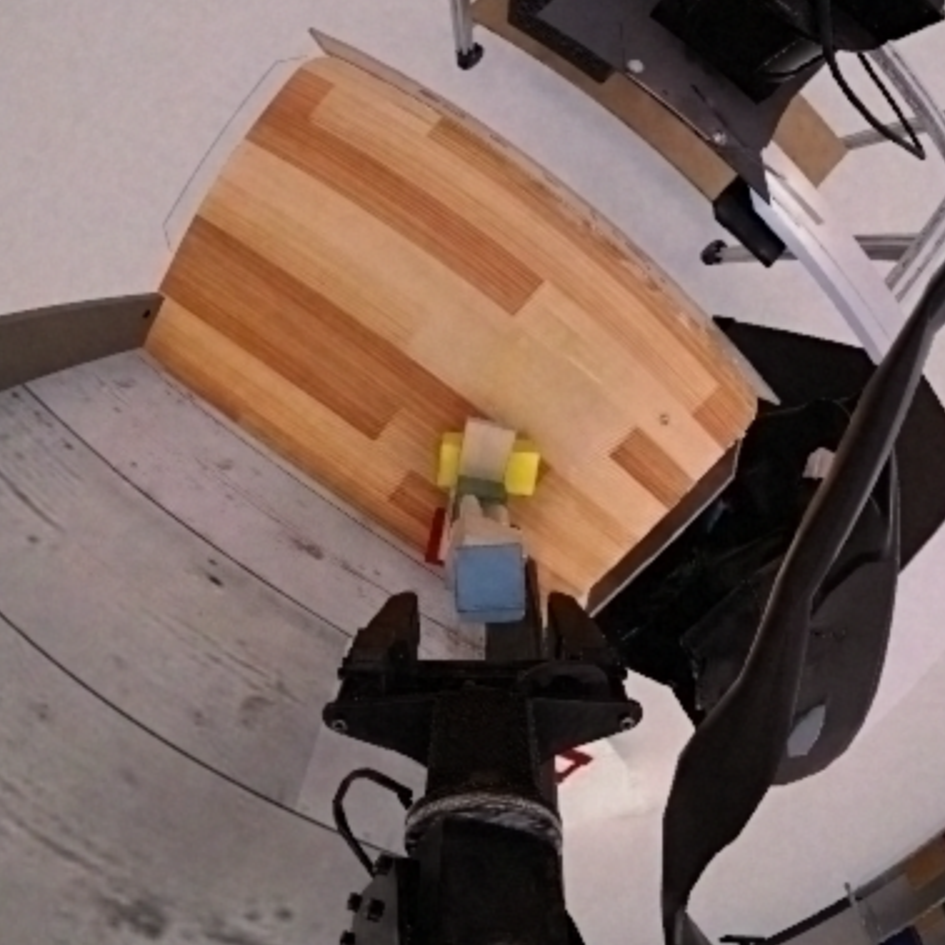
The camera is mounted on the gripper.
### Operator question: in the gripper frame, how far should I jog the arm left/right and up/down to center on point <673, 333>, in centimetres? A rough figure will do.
The in-plane displacement from the gripper axis to point <673, 333> amounts to 12 cm right and 12 cm up.

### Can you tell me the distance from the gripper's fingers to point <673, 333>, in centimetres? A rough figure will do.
The gap is 22 cm.

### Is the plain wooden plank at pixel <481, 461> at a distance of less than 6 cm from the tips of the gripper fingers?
no

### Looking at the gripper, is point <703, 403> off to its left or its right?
Pretty sure it's right.

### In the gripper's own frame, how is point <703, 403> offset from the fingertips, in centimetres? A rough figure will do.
It's 15 cm right, 8 cm up and 14 cm forward in the gripper's frame.

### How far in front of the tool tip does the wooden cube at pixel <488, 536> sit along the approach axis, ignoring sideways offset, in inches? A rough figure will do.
Something like 1 in.

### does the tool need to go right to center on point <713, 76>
yes

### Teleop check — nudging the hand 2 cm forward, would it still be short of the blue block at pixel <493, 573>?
no

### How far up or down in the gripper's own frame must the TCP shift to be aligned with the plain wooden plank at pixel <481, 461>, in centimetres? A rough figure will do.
You'd move 4 cm up.

